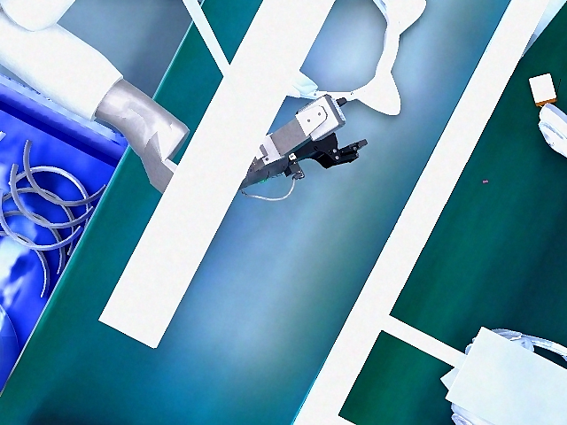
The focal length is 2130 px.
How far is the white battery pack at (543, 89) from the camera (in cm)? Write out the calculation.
Actual size ≈ 3.1 cm
Opposite edges: (532, 93), (553, 87)
Size in the image = √((553 − 532)² + (93 − 87)²) = 22 px
Distance from the camera = focal length × actual size / size in the image = 2130 × 3.1 / 22 = 300.1 cm
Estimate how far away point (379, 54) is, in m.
3.101
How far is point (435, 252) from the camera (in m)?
3.088
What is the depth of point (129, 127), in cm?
279.5
